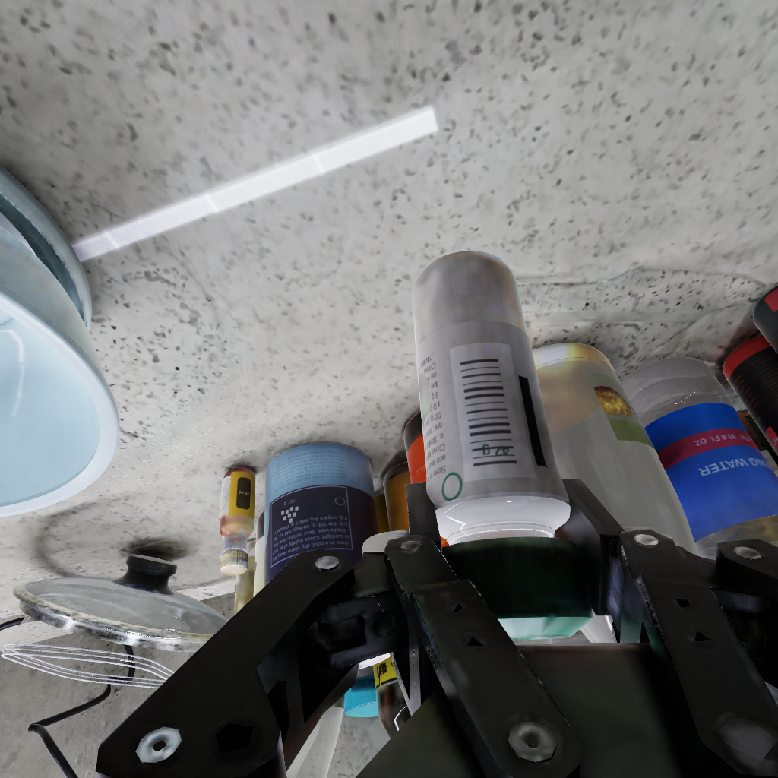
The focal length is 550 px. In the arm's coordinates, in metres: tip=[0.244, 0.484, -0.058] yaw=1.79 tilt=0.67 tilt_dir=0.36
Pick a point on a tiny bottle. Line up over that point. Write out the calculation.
Tiny bottle: at (236, 479)
Where the gripper would land: (465, 411)
Error right in the image ≈ -0.133 m
Error up in the image ≈ -0.200 m
Image right, in the arm's axes = (cos(yaw), sin(yaw)) = (cos(1.79), sin(1.79)) = (-0.217, 0.976)
Image up, in the arm's axes = (-sin(yaw), cos(yaw)) = (-0.976, -0.217)
Move = error right · image right + error up · image up = -0.133 · (-0.217, 0.976) + (-0.200) · (-0.976, -0.217) = (0.224, -0.086) m
Target = tip + move = (0.244, 0.484) + (0.224, -0.086) = (0.468, 0.398) m
Length of the move = √(0.224² + (-0.086)²) = 0.240 m
Lined up to begin with (within 0.02 m)? 0.240 ≥ 0.02, so no
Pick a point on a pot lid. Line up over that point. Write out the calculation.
Pot lid: at (77, 609)
Where the gripper would land: (465, 411)
Error right in the image ≈ -0.261 m
Error up in the image ≈ -0.257 m
Image right, in the arm's axes = (cos(yaw), sin(yaw)) = (cos(1.79), sin(1.79)) = (-0.217, 0.976)
Image up, in the arm's axes = (-sin(yaw), cos(yaw)) = (-0.976, -0.217)
Move = error right · image right + error up · image up = -0.261 · (-0.217, 0.976) + (-0.257) · (-0.976, -0.217) = (0.307, -0.199) m
Target = tip + move = (0.244, 0.484) + (0.307, -0.199) = (0.551, 0.285) m
Length of the move = √(0.307² + (-0.199)²) = 0.366 m
Lined up to begin with (within 0.02 m)? 0.366 ≥ 0.02, so no
